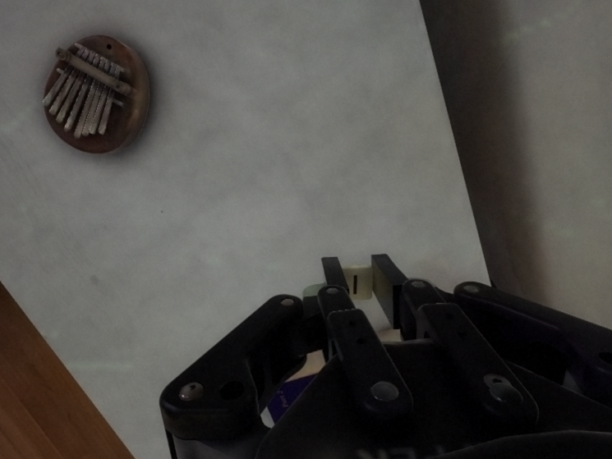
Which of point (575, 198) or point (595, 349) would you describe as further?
point (575, 198)

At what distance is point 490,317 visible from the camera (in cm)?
12.3

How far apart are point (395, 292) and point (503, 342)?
4.2 centimetres

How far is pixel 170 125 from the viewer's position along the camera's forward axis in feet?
0.706

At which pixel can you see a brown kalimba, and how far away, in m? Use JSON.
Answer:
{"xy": [94, 107], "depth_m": 0.187}

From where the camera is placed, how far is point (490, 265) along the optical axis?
36.6 centimetres

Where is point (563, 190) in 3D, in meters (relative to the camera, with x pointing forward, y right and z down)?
(0.223, 0.182, -0.028)

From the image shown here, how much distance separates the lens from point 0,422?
1.019 m

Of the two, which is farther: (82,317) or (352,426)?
(82,317)

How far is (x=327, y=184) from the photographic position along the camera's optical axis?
232 millimetres

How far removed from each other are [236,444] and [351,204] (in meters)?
0.185

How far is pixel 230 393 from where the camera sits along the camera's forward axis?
0.080 meters

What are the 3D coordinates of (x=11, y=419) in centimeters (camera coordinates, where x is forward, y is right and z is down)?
(101.9, -95.0, 61.4)

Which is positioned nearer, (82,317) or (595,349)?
(595,349)

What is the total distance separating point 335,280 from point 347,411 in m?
0.070

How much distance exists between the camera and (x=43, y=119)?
8.29 inches

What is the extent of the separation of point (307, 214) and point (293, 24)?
0.126 metres

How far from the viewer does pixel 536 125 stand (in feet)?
0.749
